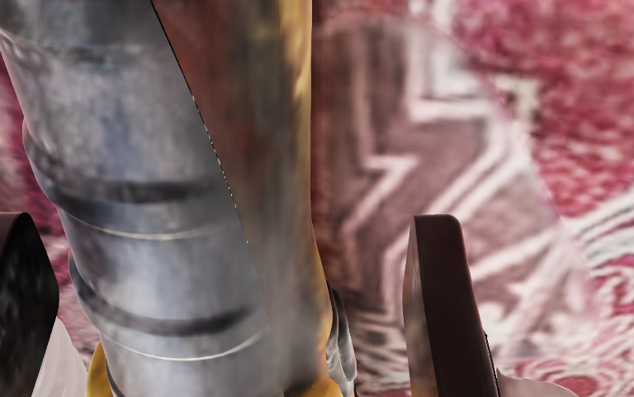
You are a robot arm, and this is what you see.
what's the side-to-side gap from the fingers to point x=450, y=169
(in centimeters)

right 3.7

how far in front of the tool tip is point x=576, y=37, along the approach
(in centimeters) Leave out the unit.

1.0

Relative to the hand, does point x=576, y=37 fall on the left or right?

right

